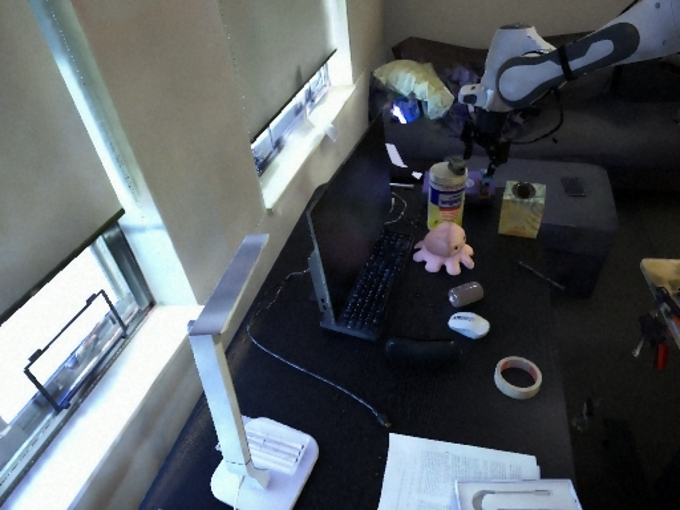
The distance from the patterned tissue box located at <514, 209> to the black computer monitor located at <365, 194> is 1.6 ft.
Comparing how far the patterned tissue box located at <514, 209> and the spot at <498, 126> are from the camera, the nearer is the spot at <498, 126>.
The image puts the wipes canister located at <450, 209> at a depth of 4.6 ft.
The direct distance between the beige tape roll located at <530, 367> and the desk lamp located at <221, 306> works out to 2.3 ft.
In camera coordinates, the black case located at <416, 353> has a depth of 3.3 ft.
The distance of the wipes canister located at <450, 209> from the spot at <498, 126> is about 1.1 ft.
The distance from the camera to the desk lamp located at <221, 306> comes out to 2.4 ft.
